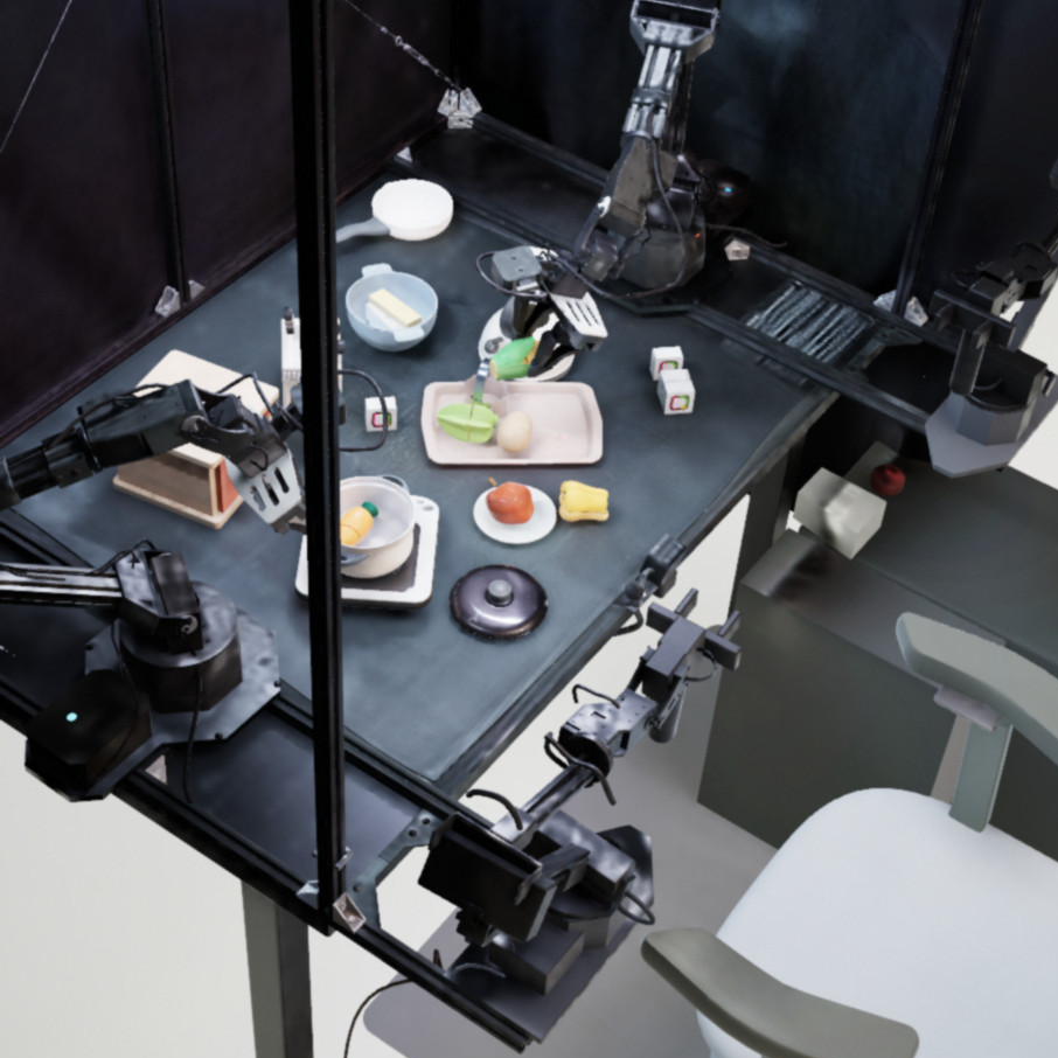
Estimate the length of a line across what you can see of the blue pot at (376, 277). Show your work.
Actual size ≈ 12.3 cm
Opposite edges: (349, 289), (430, 329)
Size in pixels = √((430 - 349)² + (329 - 289)²) = 90 px
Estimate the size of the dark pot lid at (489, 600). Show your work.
Actual size ≈ 11.3 cm
Opposite edges: (449, 595), (547, 609)
Size in pixels = √((547 - 449)² + (609 - 595)²) = 99 px
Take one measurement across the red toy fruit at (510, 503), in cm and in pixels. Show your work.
Actual size ≈ 5.4 cm
Opposite edges: (488, 509), (532, 498)
Size in pixels = √((532 - 488)² + (509 - 498)²) = 45 px
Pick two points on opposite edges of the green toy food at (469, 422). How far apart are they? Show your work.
Actual size ≈ 7.5 cm
Opposite edges: (437, 420), (496, 425)
Size in pixels = √((496 - 437)² + (425 - 420)²) = 59 px
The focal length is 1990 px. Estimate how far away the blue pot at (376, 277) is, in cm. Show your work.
Distance = focal length × actual size / size in pixels = 1990 × 12.3 / 90 = 272.0 cm
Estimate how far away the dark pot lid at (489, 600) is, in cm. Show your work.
Distance = focal length × actual size / size in pixels = 1990 × 11.3 / 99 = 227.1 cm
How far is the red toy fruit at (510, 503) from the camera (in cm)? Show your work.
Distance = focal length × actual size / size in pixels = 1990 × 5.4 / 45 = 238.8 cm
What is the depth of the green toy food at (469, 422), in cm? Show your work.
Distance = focal length × actual size / size in pixels = 1990 × 7.5 / 59 = 253.0 cm
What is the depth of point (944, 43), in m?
2.44
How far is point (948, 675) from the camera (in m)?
2.40
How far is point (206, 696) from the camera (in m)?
2.10
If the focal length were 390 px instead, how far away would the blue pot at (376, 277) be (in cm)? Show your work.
Distance = focal length × actual size / size in pixels = 390 × 12.3 / 90 = 53.3 cm
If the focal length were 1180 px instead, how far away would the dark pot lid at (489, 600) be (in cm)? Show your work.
Distance = focal length × actual size / size in pixels = 1180 × 11.3 / 99 = 134.7 cm
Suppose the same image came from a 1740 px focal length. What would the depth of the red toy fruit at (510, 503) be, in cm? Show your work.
Distance = focal length × actual size / size in pixels = 1740 × 5.4 / 45 = 208.8 cm
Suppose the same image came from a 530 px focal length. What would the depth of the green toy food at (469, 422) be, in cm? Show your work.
Distance = focal length × actual size / size in pixels = 530 × 7.5 / 59 = 67.4 cm
